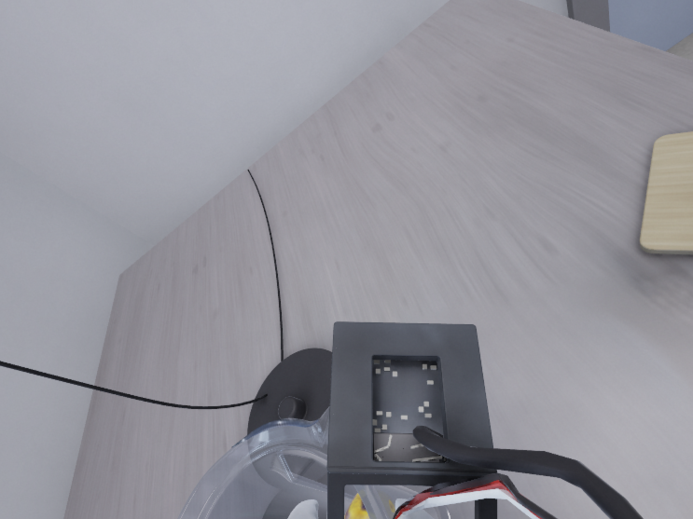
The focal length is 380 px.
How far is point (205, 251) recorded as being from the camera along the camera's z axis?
0.905 metres

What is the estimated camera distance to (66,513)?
2.183 ft

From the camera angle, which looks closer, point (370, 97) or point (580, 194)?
point (580, 194)

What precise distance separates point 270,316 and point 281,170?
1.334 ft

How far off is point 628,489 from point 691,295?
17.9 centimetres

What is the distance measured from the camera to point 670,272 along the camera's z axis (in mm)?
350

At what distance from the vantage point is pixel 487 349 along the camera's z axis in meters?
0.406

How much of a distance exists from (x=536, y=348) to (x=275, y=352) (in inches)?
14.81

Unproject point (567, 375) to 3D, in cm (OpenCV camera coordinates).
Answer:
(21.1, 11.2, 35.0)

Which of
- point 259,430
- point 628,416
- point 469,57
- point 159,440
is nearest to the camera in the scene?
point 259,430

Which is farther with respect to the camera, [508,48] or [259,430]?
[508,48]

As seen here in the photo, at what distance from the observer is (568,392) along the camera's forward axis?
1.121 ft

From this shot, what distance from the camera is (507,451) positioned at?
0.268 feet

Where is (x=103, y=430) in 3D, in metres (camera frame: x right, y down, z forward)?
(-0.485, 0.343, 0.742)

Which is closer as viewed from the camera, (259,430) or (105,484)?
(259,430)

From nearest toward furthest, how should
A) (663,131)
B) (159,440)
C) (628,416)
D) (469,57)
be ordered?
(628,416) < (663,131) < (159,440) < (469,57)

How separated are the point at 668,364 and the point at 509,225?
0.726 ft

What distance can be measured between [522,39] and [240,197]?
675 mm

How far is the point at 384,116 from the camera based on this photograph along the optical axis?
30.70 inches

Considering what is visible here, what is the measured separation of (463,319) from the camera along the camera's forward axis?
1.450 feet

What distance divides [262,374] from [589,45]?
695 mm

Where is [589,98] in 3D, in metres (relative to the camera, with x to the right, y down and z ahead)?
(0.328, -0.216, 0.515)

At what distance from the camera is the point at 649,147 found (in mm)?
429
